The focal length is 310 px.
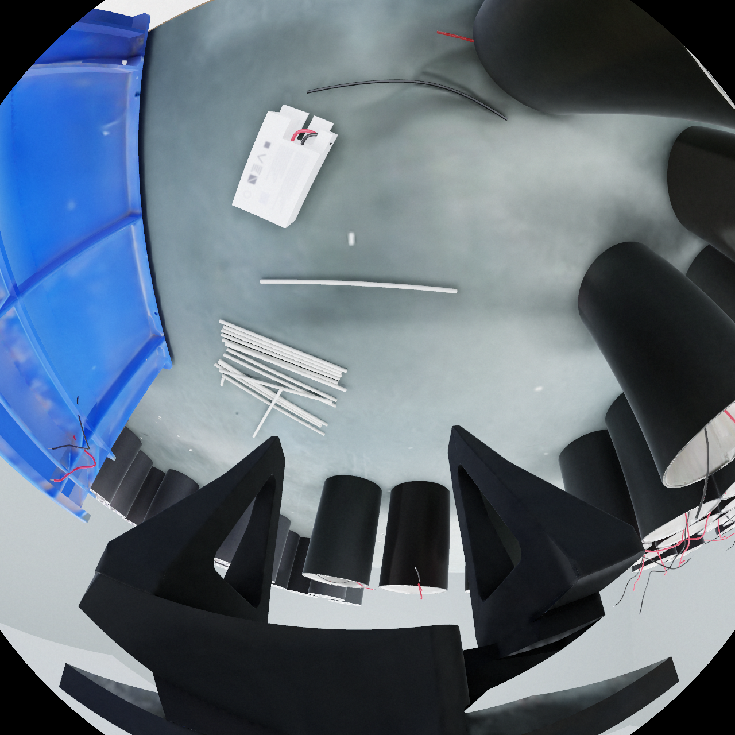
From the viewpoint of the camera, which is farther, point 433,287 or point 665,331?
point 433,287

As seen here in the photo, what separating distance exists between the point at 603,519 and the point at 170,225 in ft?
1.053

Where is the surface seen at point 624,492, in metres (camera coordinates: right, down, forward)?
(0.285, 0.139, 0.243)

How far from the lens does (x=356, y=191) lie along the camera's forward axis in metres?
0.189

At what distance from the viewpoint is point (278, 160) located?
161 millimetres

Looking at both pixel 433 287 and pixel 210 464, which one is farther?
pixel 210 464

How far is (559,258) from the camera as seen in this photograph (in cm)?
19.4

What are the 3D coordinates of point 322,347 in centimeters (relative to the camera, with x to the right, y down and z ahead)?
(-4.2, -1.9, 28.8)

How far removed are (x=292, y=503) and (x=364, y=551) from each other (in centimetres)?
24.9

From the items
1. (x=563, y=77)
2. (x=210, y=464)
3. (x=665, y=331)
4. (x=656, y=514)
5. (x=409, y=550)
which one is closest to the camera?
(x=563, y=77)

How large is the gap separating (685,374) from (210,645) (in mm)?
196

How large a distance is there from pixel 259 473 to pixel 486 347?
225 millimetres

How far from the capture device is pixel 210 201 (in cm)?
20.1

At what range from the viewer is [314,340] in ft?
0.929

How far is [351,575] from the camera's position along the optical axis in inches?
13.33

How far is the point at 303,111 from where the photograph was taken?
0.500ft

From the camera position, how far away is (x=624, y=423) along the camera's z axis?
0.251m
